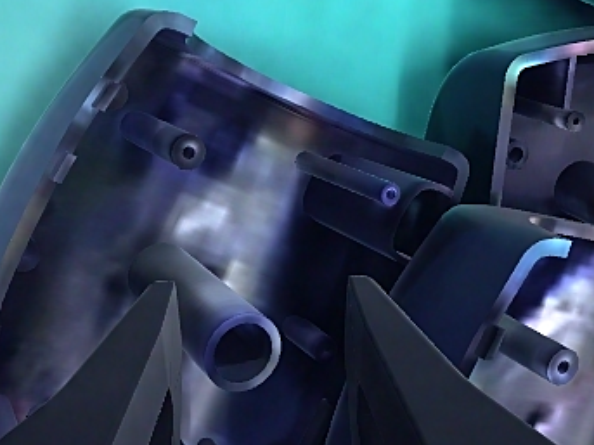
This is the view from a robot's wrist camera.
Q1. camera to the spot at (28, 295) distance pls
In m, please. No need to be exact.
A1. roughly 0.21 metres

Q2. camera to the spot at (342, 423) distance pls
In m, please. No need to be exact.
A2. roughly 0.18 metres

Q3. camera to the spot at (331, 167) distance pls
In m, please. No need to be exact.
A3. roughly 0.22 metres

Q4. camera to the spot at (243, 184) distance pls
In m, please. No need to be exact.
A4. roughly 0.23 metres

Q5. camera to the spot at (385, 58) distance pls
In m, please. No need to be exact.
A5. roughly 0.26 metres

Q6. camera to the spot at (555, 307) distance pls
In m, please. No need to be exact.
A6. roughly 0.22 metres

